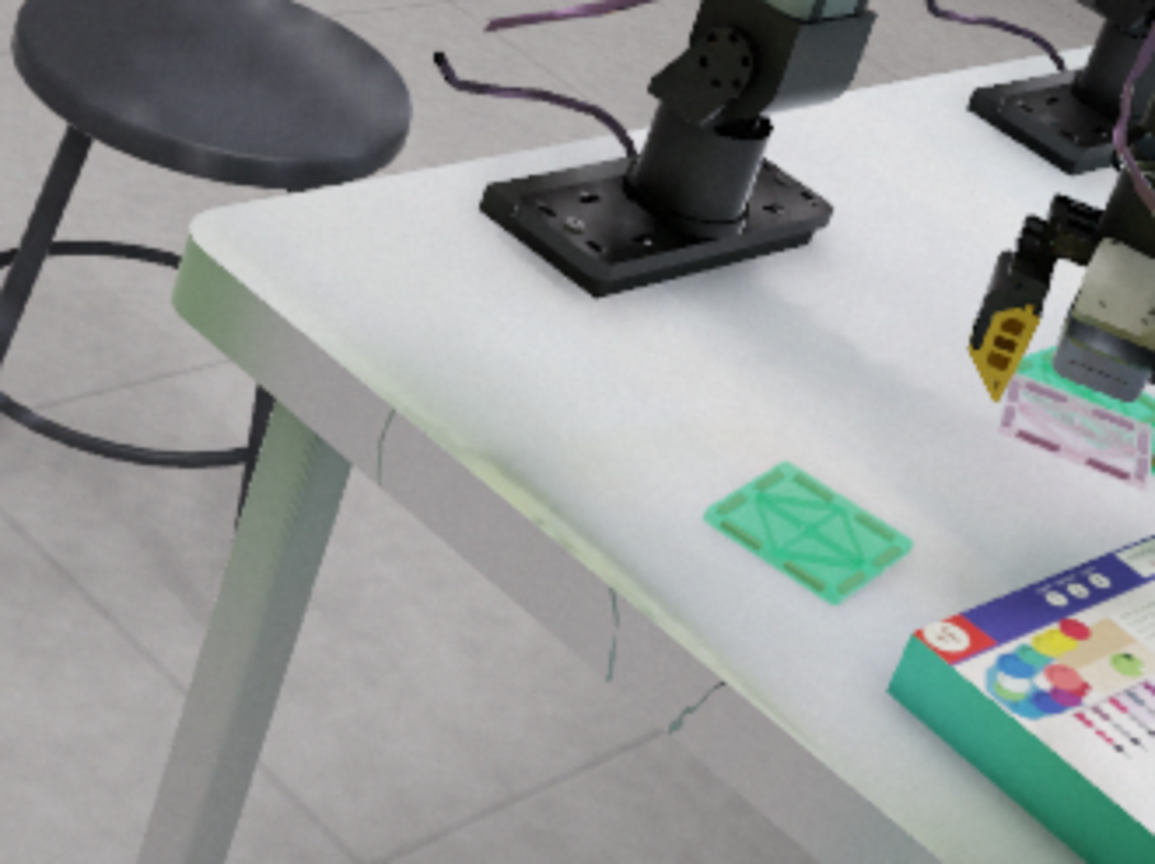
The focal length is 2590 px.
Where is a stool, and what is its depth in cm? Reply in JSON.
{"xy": [260, 103], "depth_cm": 201.7}
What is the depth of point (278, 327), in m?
1.205
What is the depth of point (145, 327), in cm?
254.1
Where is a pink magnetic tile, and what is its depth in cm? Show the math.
Position in the image: (1051, 421)
Edges: (1001, 400), (1150, 460)
Apparent span = sqrt((1150 - 1001)^2 + (460 - 400)^2) = 161 px
Real span ≈ 7.6 cm
Depth = focal length * real span / apparent span = 2590 * 7.6 / 161 = 122.3 cm
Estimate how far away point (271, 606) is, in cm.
132.1
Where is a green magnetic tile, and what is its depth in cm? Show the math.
Position in the image: (806, 508)
Edges: (738, 487), (878, 576)
Apparent span = sqrt((878 - 738)^2 + (576 - 487)^2) = 166 px
Real span ≈ 7.7 cm
Depth = focal length * real span / apparent span = 2590 * 7.7 / 166 = 120.1 cm
